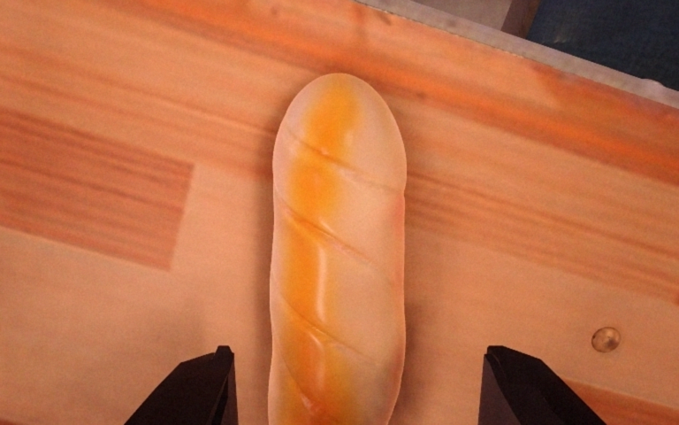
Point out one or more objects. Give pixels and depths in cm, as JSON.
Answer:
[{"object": "toy bread roll", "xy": [347, 342], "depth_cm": 13.3}]

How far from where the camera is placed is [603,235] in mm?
154

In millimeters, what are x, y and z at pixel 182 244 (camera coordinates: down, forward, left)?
(8, 153, 41)

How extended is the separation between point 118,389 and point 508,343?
110 millimetres

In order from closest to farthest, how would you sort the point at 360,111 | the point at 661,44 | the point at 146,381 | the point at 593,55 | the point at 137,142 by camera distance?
the point at 360,111, the point at 137,142, the point at 146,381, the point at 661,44, the point at 593,55

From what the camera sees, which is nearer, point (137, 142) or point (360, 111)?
point (360, 111)

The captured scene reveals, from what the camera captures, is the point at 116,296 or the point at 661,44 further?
the point at 661,44

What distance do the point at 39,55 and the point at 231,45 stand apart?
4.5 centimetres

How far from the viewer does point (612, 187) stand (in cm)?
15.0

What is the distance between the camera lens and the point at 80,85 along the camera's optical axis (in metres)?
0.140

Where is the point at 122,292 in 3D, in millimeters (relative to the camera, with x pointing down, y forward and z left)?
(21, 158, 58)

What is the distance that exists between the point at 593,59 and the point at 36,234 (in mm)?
394

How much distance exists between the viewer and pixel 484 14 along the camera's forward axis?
2.007 ft

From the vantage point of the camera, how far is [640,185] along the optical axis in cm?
15.0

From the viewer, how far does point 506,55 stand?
0.139 m

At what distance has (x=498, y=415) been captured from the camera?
0.361ft

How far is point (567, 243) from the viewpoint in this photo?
154mm

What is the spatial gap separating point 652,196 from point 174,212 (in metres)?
0.121
